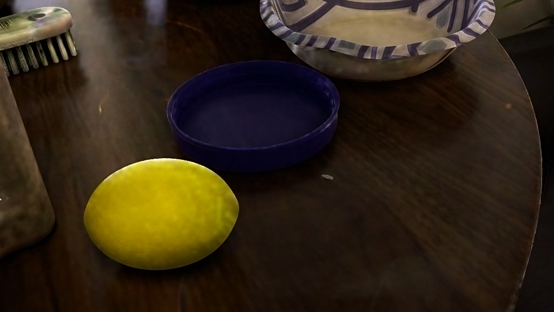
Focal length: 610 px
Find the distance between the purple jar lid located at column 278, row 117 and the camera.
34.5 cm
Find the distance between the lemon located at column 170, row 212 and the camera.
22.9 cm
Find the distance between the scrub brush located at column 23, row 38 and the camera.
39.7 cm
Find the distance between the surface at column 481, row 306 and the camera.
23.2 cm
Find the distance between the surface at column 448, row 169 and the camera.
30.2 cm
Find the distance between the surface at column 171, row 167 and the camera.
24.0 cm
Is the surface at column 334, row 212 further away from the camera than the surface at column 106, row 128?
no
